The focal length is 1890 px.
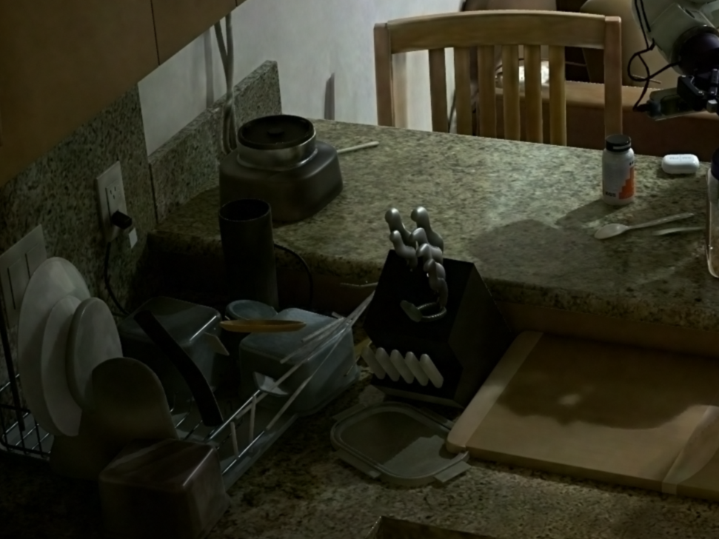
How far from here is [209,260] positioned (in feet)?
9.994

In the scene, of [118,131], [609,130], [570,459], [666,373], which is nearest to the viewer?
[570,459]

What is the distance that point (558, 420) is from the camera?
8.607 ft

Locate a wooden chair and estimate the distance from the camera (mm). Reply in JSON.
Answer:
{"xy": [557, 36], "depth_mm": 3585}

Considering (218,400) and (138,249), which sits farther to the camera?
(138,249)

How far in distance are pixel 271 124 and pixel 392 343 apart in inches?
22.98

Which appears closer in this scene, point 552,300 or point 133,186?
point 552,300

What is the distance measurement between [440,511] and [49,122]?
73.8cm

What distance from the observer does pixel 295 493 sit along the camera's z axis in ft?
8.343

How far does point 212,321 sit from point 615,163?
0.688 metres

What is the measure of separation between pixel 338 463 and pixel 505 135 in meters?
1.244

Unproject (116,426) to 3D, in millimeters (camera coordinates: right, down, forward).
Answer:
(-323, 209, 2525)

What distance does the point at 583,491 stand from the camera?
2497 mm

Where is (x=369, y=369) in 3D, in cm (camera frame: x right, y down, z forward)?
(1.4, 14.9, 281.8)

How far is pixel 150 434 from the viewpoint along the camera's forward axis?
2.517 metres

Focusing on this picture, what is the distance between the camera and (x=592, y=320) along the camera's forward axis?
2.801 meters

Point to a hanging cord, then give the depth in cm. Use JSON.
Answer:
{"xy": [230, 103], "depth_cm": 319.8}

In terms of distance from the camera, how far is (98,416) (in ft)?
8.302

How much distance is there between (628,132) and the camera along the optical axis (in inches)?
159.89
